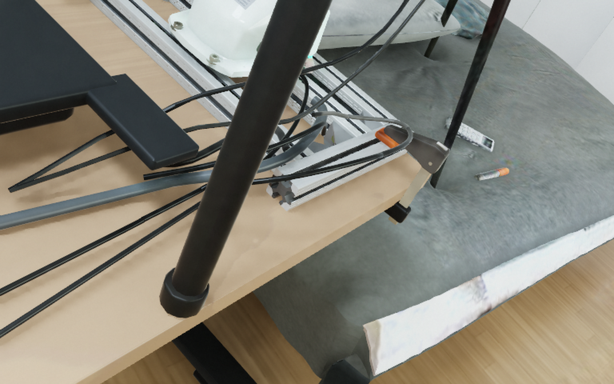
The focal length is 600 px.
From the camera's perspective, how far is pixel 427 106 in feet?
5.254

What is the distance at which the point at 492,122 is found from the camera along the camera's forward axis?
5.450 ft

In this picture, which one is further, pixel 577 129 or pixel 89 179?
pixel 577 129

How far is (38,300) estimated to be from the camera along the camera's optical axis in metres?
0.508

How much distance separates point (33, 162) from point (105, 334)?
216mm

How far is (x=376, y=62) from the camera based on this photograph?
1.689m

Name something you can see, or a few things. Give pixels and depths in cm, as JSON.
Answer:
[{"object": "white remote", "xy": [473, 136], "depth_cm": 157.3}]

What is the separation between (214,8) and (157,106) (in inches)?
8.61

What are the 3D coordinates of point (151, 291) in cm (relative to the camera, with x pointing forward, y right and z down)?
(55.6, -14.3, 9.2)

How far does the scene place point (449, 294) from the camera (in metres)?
1.183

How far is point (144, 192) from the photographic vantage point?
24.62 inches

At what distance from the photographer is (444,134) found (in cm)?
154.4

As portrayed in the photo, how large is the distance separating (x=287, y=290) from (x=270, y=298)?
9.5 cm

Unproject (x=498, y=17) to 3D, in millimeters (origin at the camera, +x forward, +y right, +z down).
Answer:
(1213, 385, -351)

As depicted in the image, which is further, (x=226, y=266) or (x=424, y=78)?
(x=424, y=78)

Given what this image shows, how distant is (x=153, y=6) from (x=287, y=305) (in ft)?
2.041

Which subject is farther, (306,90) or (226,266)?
(306,90)

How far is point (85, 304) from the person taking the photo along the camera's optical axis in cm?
52.2
